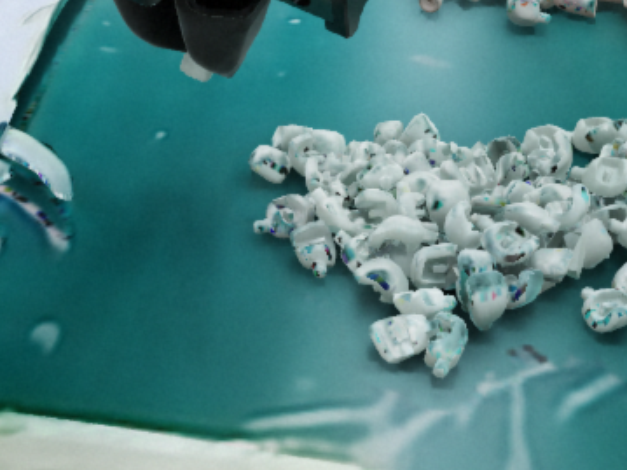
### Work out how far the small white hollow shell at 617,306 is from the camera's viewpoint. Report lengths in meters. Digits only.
0.265

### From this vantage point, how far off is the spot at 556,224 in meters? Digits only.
0.272

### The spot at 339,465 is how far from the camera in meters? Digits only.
0.229

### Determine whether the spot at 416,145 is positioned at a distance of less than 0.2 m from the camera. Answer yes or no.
no

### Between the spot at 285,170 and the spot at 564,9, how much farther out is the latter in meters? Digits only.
0.096

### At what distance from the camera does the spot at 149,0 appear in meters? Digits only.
0.215

